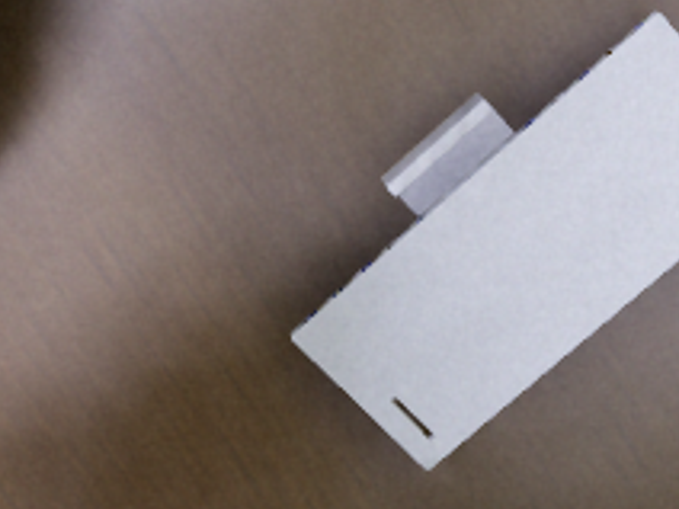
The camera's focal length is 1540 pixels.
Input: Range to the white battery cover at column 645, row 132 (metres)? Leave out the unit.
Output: 0.171
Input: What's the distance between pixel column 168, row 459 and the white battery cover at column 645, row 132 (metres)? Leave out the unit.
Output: 0.066
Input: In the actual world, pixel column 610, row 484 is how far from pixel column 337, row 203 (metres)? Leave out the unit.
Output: 0.047
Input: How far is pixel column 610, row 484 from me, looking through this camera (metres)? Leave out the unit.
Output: 0.185
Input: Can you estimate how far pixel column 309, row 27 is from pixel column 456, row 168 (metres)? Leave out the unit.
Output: 0.023
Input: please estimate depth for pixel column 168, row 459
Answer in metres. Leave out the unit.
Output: 0.182
